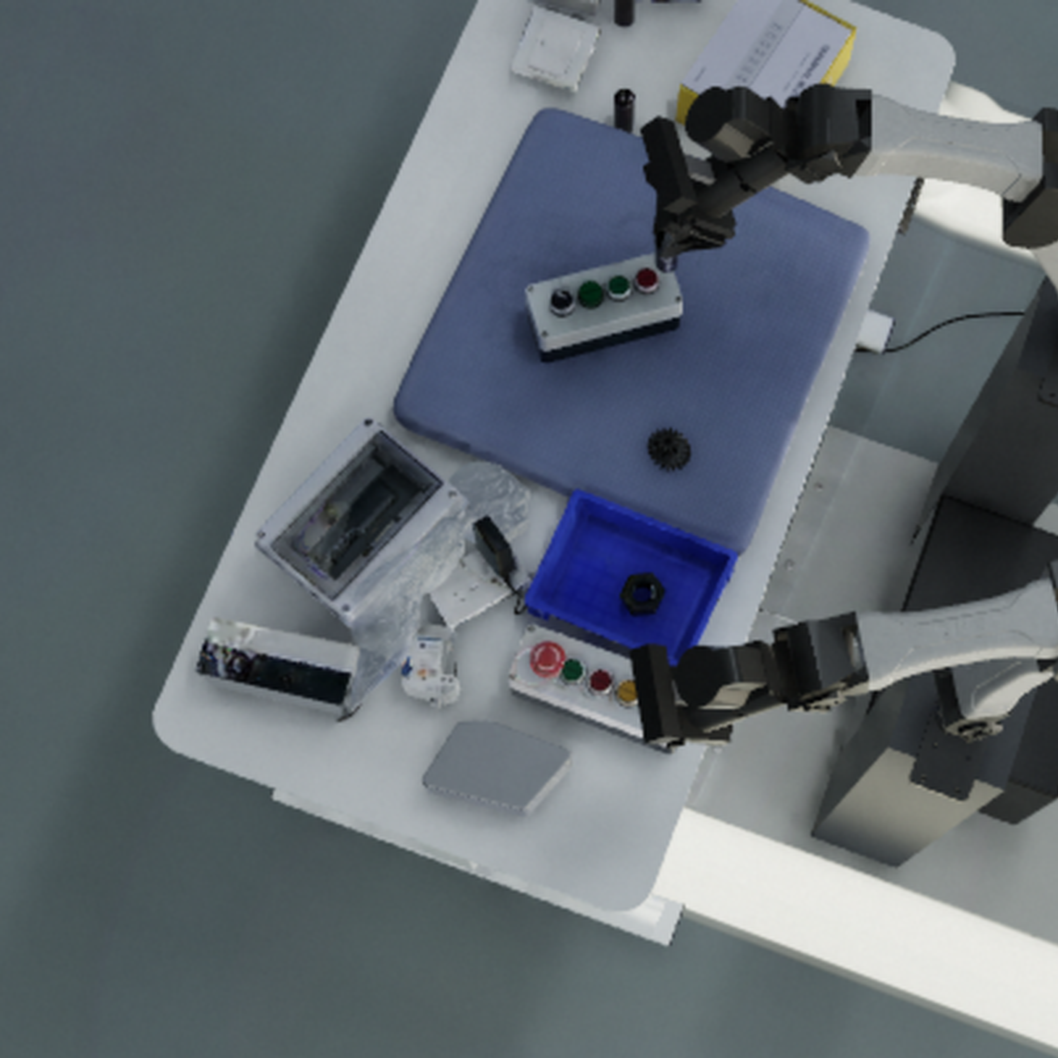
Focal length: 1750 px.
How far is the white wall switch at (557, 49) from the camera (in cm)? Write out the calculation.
Actual size ~ 8.8 cm
Edges: (522, 36), (587, 61)
Apparent size = sqrt((587 - 522)**2 + (61 - 36)**2) = 70 px
Depth = focal length * actual size / apparent size = 1750 * 8.8 / 70 = 220.0 cm
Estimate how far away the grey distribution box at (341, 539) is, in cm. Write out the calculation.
Actual size ~ 19.3 cm
Edges: (299, 585), (419, 459)
Apparent size = sqrt((419 - 299)**2 + (585 - 459)**2) = 174 px
Depth = focal length * actual size / apparent size = 1750 * 19.3 / 174 = 194.1 cm
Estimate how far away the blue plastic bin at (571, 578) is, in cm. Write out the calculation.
Actual size ~ 20.1 cm
Edges: (546, 548), (711, 614)
Apparent size = sqrt((711 - 546)**2 + (614 - 548)**2) = 178 px
Depth = focal length * actual size / apparent size = 1750 * 20.1 / 178 = 197.6 cm
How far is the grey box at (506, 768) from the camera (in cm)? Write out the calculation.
Actual size ~ 13.8 cm
Edges: (438, 751), (559, 781)
Apparent size = sqrt((559 - 438)**2 + (781 - 751)**2) = 125 px
Depth = focal length * actual size / apparent size = 1750 * 13.8 / 125 = 193.2 cm
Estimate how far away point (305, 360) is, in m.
2.866
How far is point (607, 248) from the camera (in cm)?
209.7
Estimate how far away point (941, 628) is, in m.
1.580
